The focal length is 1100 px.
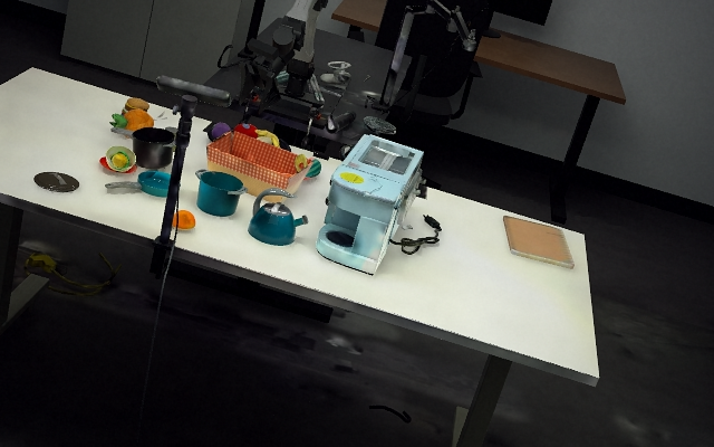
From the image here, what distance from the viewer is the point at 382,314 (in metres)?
2.648

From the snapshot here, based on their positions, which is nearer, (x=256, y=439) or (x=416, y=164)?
(x=416, y=164)

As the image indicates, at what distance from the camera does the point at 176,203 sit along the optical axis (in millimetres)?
2599

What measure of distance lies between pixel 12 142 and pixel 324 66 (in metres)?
1.471

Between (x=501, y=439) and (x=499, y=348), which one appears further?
(x=501, y=439)

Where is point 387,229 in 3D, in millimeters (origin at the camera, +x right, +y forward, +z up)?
(77, 2770, -15)

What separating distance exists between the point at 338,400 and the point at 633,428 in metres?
1.125

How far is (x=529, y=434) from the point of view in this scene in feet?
12.416

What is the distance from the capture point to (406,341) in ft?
13.627

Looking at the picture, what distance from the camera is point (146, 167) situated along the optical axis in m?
3.029

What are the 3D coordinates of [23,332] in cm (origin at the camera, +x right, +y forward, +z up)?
(-107.2, 355.0, -35.0)

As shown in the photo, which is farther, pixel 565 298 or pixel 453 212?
pixel 453 212

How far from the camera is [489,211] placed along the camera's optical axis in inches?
134.90

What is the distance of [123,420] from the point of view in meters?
3.268

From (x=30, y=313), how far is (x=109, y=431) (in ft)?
2.167

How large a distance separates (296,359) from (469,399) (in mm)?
627

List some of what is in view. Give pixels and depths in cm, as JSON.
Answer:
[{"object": "black pot", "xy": [157, 150], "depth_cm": 300.9}, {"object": "teal kettle", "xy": [275, 232], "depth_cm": 280.4}, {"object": "teal frying pan", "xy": [155, 186], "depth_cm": 295.1}, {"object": "teal pot", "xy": [215, 196], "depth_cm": 284.9}, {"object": "light blue kitchen appliance", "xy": [364, 210], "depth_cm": 275.1}, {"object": "brown board", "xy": [531, 244], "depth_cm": 324.1}]

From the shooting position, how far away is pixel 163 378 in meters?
3.520
